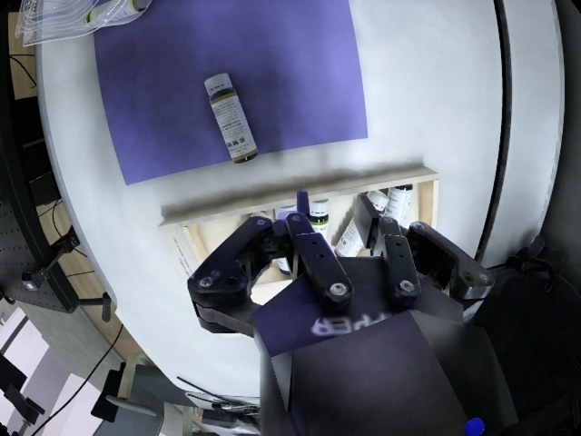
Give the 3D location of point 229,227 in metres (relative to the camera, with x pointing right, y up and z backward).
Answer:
(-0.065, -0.010, -0.255)

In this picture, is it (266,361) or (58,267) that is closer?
(266,361)

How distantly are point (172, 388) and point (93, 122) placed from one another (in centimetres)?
145.8

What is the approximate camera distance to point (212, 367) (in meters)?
0.399

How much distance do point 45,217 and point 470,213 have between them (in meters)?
2.023

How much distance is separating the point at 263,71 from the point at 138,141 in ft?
0.470

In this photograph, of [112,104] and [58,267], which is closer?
[112,104]

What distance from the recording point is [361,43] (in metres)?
0.173

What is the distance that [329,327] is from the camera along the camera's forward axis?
7.2 cm

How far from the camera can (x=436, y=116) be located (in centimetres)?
20.1

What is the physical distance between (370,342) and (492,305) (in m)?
0.369

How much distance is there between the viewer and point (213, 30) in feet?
0.541

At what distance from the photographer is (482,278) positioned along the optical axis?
8.5 centimetres

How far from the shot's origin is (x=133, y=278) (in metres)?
0.295

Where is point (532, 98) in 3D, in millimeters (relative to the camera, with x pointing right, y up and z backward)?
(311, 153, -175)

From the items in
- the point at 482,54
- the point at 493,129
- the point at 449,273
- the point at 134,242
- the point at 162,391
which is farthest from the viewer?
the point at 162,391

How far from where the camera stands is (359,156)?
223 mm
